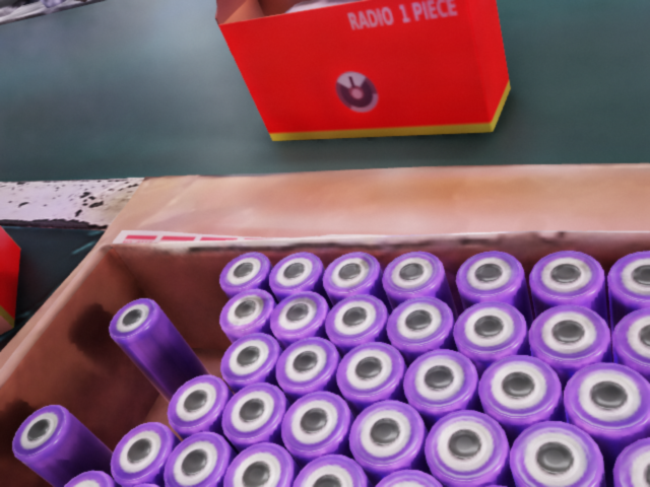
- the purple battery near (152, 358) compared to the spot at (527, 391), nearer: the spot at (527, 391)
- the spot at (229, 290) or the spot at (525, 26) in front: the spot at (229, 290)
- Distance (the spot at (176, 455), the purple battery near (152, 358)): 5.4 cm
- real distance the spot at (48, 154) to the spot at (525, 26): 39.2 cm
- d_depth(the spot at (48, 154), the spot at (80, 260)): 14.9 cm
